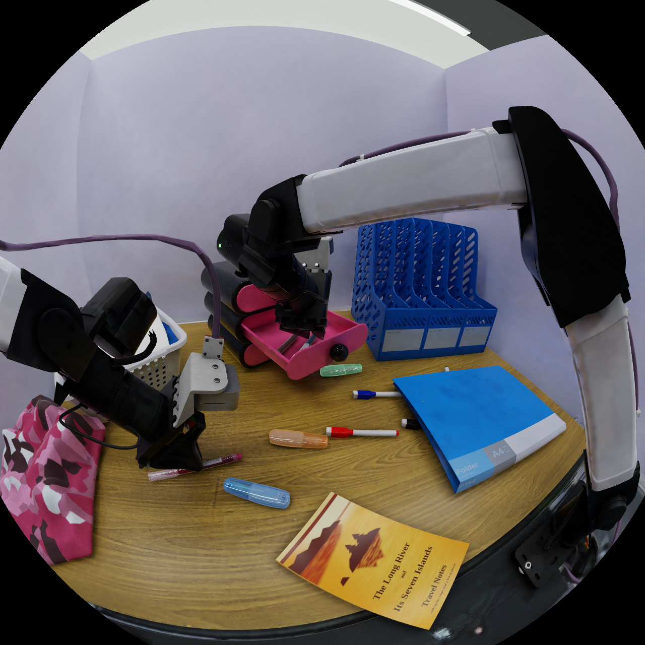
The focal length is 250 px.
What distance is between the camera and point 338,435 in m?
0.348

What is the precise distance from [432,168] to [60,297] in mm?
275

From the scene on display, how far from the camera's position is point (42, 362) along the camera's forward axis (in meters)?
0.093

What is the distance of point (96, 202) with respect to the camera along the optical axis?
0.459 metres

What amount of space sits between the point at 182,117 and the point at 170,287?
49.6cm

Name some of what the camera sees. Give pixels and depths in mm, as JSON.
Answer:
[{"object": "blue binder", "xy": [484, 438], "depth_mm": 301}, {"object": "orange book", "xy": [412, 584], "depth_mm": 138}, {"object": "orange highlighter", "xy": [293, 439], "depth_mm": 329}, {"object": "blue highlighter", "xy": [275, 496], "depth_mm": 245}, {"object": "blue file rack", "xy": [435, 335], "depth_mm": 526}]

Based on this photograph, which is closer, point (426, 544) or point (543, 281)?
point (543, 281)

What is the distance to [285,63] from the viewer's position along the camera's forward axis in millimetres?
430

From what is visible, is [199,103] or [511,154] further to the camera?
[199,103]

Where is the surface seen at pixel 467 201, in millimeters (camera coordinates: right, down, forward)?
(96, -80, 134)

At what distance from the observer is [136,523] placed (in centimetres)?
17.9

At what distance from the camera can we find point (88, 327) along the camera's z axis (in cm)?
14.9

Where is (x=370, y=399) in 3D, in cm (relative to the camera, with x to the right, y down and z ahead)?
(8.5, 13.7, 43.0)

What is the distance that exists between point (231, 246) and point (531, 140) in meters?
0.313

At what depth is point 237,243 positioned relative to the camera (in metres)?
0.288

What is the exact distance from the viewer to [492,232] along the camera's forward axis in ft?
1.896

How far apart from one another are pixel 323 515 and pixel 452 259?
66.7 centimetres

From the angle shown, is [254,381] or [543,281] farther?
[254,381]
